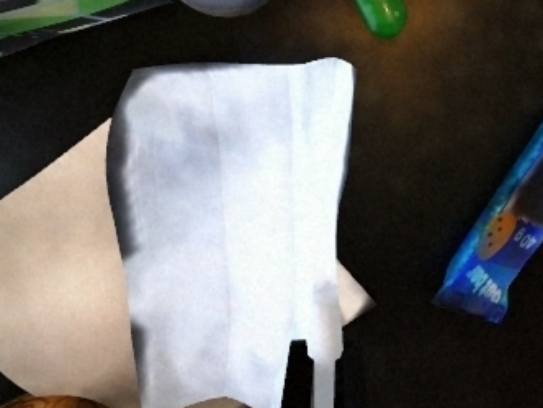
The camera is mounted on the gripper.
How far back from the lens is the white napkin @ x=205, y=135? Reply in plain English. The picture puts the white napkin @ x=205, y=135 at a depth of 18.5 cm.
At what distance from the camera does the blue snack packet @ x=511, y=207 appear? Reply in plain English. The blue snack packet @ x=511, y=207 appears at a camera distance of 20.6 cm.
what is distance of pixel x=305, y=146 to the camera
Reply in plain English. Pixel x=305, y=146 is at a depth of 15.6 cm.
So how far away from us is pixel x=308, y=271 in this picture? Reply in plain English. From the viewpoint of this photo, pixel x=308, y=271 is 16.7 cm away.
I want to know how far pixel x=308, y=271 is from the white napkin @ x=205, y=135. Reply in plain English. Pixel x=308, y=271 and the white napkin @ x=205, y=135 are 7.7 cm apart.
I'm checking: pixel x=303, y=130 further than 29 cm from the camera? no
